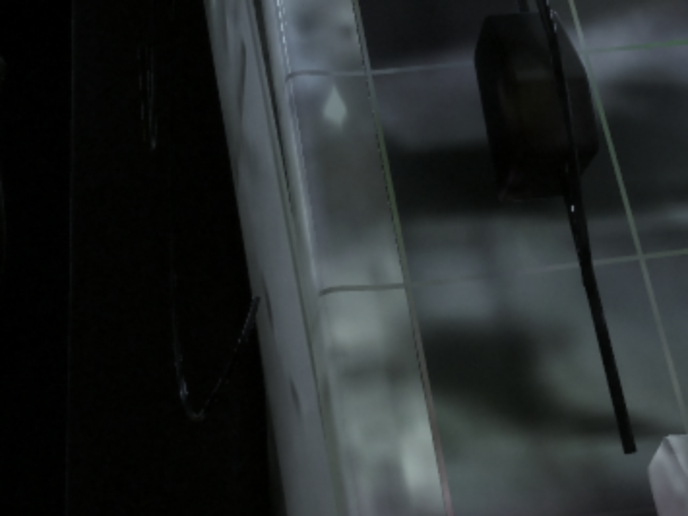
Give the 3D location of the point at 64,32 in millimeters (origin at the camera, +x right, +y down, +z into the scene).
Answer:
(-345, -279, 1229)

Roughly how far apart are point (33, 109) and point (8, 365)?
31.8 cm

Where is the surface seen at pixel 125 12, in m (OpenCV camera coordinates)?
(-0.227, -0.254, 1.034)

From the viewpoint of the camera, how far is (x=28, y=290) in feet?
3.58

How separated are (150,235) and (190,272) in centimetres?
5.3

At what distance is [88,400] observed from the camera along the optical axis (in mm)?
874

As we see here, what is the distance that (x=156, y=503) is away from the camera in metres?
0.85

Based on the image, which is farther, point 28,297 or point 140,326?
point 28,297

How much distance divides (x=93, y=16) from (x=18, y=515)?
1.697 ft

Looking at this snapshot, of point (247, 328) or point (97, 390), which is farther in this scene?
point (97, 390)

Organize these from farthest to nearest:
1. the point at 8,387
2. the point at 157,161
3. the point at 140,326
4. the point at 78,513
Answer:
the point at 8,387 → the point at 157,161 → the point at 140,326 → the point at 78,513

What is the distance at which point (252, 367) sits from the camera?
91.3 centimetres

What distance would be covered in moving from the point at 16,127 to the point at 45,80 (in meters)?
0.07

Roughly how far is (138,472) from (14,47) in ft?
1.98

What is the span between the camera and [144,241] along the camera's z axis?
36.83 inches

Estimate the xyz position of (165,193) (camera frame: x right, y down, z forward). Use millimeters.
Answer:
(-173, -63, 959)

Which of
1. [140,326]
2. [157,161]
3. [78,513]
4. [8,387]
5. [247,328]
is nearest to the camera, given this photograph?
[247,328]

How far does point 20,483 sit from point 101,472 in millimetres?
205

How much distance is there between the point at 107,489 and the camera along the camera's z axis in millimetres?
848

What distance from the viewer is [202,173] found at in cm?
97.3

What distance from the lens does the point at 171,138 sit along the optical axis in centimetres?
85.6

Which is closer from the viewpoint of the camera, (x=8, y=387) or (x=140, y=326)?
(x=140, y=326)

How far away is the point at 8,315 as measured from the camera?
1.08m
